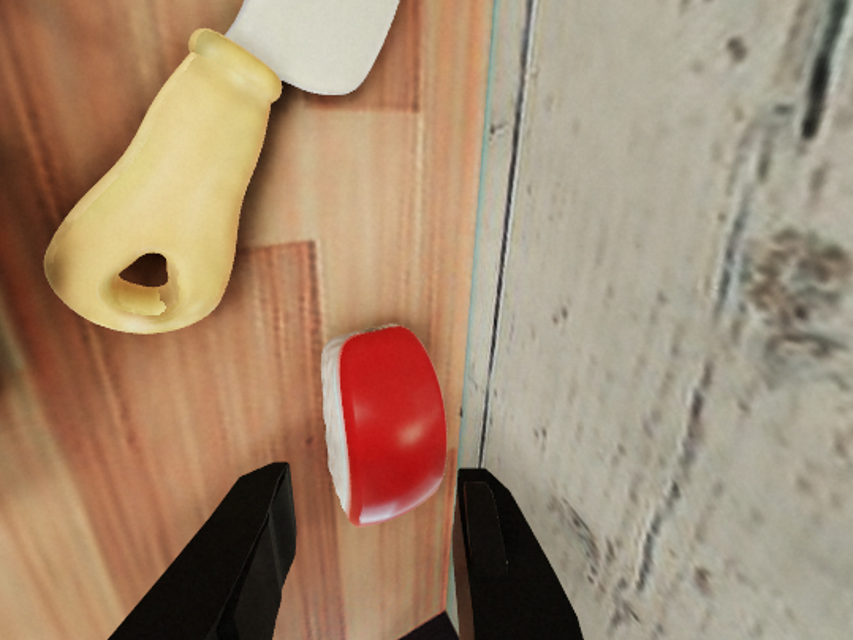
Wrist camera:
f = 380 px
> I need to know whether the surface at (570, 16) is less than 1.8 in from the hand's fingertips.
No
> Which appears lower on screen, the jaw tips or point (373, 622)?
Point (373, 622)
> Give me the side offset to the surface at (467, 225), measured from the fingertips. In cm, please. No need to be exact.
3 cm right
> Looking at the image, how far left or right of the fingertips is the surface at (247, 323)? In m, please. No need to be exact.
0.03 m left
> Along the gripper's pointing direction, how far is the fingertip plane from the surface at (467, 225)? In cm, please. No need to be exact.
5 cm
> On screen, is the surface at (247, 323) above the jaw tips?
Yes
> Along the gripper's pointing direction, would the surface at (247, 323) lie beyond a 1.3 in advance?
No
